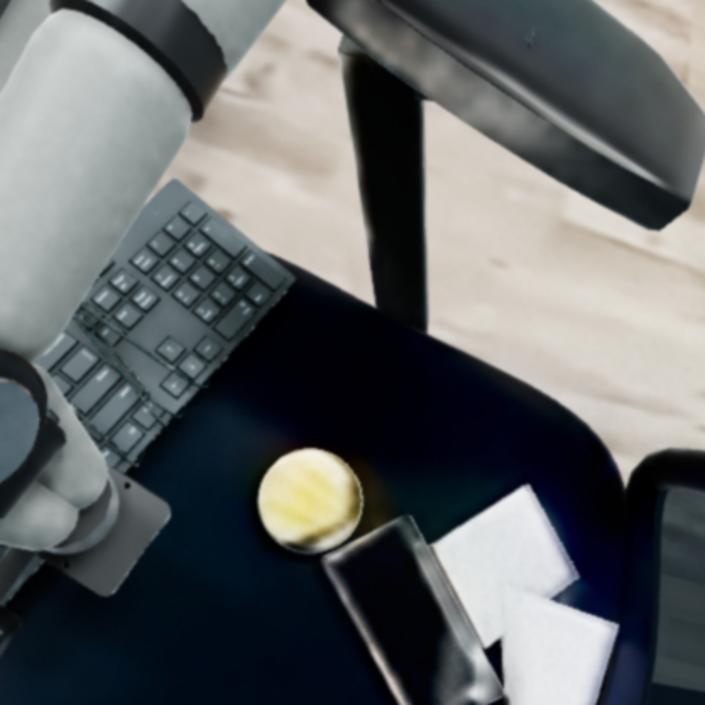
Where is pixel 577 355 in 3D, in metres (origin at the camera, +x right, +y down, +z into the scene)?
(0.385, 0.010, 1.203)

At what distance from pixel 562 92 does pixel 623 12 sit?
1.28 meters

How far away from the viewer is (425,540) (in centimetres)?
57.1

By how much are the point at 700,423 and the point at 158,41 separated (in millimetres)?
1191

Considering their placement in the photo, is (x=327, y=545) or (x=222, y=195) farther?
(x=222, y=195)

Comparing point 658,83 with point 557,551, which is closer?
point 658,83

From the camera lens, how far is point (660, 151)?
0.40 meters

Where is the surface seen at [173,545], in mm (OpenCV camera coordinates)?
(-135, 147, 525)

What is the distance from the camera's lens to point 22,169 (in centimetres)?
26.2

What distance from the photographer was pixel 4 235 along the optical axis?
259 millimetres

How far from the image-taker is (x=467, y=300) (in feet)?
3.89

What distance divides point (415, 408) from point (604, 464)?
0.616 ft

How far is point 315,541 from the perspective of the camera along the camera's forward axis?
1.735 ft

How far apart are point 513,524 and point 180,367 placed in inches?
11.84

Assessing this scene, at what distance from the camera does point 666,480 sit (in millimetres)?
595

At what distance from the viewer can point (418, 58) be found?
1.265 ft

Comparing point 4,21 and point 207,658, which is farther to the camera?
point 4,21
